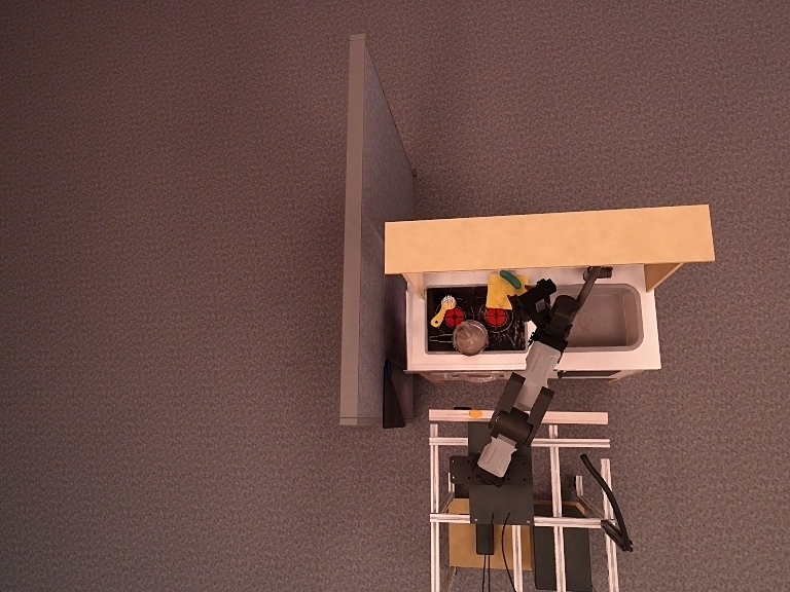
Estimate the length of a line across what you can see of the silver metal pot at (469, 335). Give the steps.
True size ≈ 8.4 cm
Edge pixels: (455, 348), (467, 319)
Size in pixels = √((467 - 455)² + (348 - 319)²) = 31 px
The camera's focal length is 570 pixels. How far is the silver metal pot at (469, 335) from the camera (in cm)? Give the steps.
Distance = focal length × true size / size in pixels = 570 × 8.4 / 31 = 154.5 cm
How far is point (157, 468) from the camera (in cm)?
231.6
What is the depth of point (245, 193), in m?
2.513
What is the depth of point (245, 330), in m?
2.376
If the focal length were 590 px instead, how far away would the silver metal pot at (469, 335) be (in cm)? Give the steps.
Distance = focal length × true size / size in pixels = 590 × 8.4 / 31 = 159.9 cm
